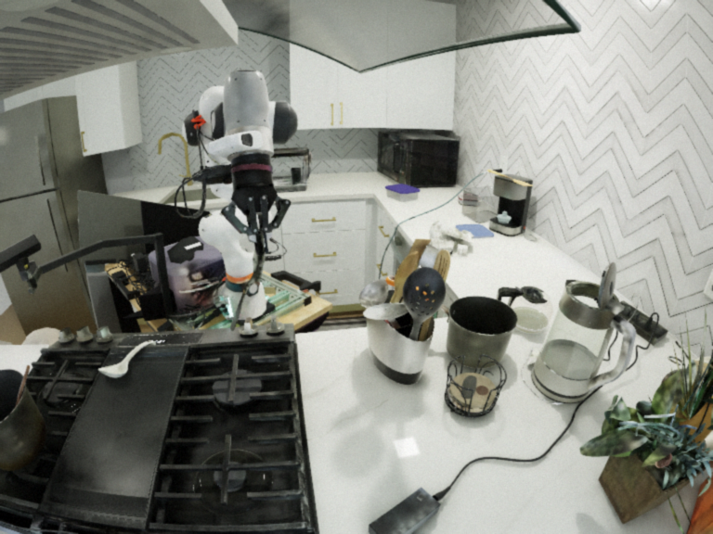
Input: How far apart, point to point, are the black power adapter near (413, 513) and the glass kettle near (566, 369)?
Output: 44 cm
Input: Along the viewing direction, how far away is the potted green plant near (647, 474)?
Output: 37 cm
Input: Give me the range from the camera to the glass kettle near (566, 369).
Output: 67 cm
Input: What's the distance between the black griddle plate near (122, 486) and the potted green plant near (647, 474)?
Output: 86 cm
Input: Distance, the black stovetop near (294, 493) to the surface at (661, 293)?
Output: 120 cm
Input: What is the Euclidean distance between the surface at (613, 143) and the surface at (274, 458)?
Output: 143 cm
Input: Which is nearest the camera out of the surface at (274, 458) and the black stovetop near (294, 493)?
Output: the black stovetop near (294, 493)
